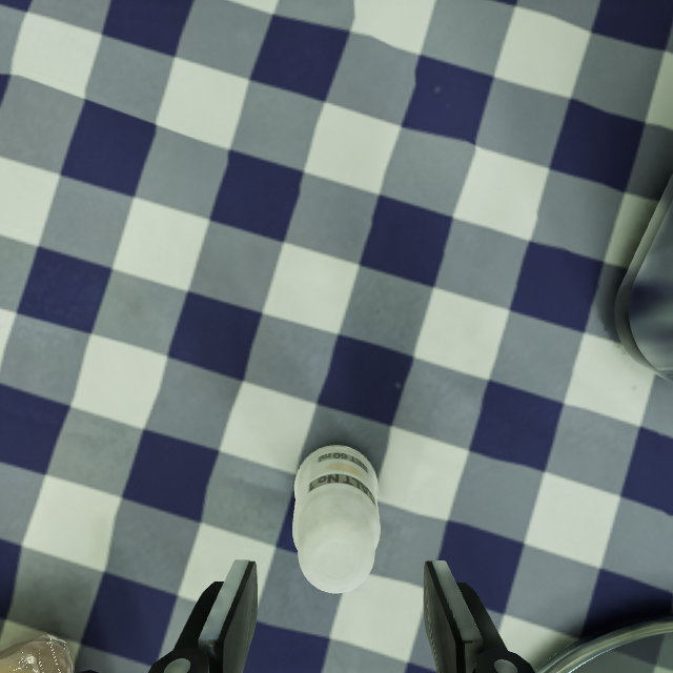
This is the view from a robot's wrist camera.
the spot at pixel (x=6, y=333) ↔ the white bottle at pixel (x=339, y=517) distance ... 207 mm.
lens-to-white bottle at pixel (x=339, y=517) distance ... 142 mm.
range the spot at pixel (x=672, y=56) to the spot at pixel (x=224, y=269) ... 277 mm.
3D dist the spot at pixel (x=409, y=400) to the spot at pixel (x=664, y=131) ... 206 mm.
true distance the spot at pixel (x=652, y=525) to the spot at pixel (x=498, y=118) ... 239 mm.
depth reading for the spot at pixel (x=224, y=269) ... 213 mm.
